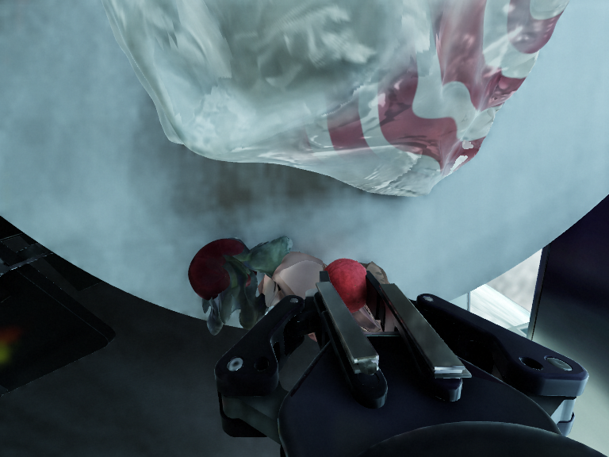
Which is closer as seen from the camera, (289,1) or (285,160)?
(289,1)

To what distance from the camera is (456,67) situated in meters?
0.117

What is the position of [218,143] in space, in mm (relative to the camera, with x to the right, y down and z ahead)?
(-44, -43, 96)

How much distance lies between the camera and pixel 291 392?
64 millimetres

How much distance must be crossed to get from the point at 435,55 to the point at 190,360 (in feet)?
6.318

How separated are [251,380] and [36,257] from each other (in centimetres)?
44.3

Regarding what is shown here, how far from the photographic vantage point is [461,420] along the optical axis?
5.5cm

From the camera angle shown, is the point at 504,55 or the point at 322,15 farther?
the point at 504,55

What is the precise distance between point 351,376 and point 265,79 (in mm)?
137

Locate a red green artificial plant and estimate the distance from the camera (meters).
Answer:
(237, 268), 0.235 meters

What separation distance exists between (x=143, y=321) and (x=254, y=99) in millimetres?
1683

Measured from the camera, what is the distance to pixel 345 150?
0.142 metres

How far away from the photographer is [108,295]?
1154 mm

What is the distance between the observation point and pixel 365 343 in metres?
0.070

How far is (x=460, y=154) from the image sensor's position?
25.4cm

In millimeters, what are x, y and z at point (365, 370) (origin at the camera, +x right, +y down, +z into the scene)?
(20, 46, 61)

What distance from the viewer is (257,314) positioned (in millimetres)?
253
